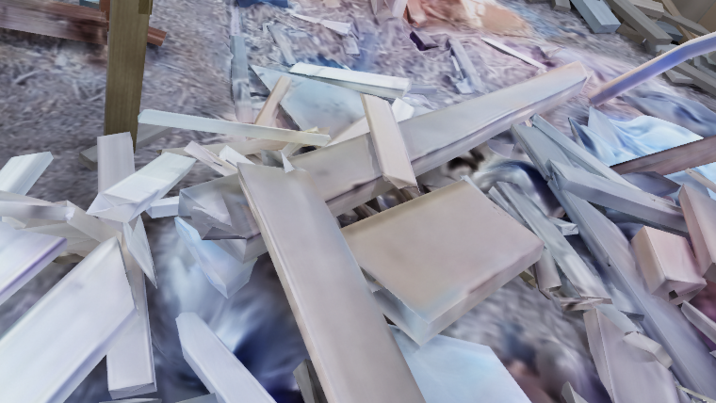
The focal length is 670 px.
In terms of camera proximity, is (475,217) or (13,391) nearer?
(13,391)

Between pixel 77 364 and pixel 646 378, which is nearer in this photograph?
pixel 77 364

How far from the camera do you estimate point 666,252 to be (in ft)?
2.871

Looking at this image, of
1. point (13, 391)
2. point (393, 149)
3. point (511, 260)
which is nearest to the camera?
point (13, 391)

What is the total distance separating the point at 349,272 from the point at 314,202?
0.281 ft

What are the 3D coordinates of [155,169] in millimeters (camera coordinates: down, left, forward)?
(-37, 230, 741)

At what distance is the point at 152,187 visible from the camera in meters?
0.655

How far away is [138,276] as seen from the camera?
61.6 cm

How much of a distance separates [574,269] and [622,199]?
0.643 ft

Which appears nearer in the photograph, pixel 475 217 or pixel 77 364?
pixel 77 364

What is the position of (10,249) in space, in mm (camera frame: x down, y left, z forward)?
(44, 329, 596)

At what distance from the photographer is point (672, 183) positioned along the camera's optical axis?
1.051 metres

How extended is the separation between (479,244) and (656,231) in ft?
1.100

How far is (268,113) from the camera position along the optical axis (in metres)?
1.099

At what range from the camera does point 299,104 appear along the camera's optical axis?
1128 mm

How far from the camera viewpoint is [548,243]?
2.734ft

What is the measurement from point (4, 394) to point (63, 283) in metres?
0.119

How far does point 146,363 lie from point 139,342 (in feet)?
0.080

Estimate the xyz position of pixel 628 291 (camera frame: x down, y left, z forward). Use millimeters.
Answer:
(109, -317, 838)

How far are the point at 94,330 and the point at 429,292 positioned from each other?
0.294 meters

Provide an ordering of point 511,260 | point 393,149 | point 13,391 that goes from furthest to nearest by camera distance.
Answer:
point 393,149 > point 511,260 > point 13,391

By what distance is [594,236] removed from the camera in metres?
0.877

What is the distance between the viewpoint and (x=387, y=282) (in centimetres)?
59.1
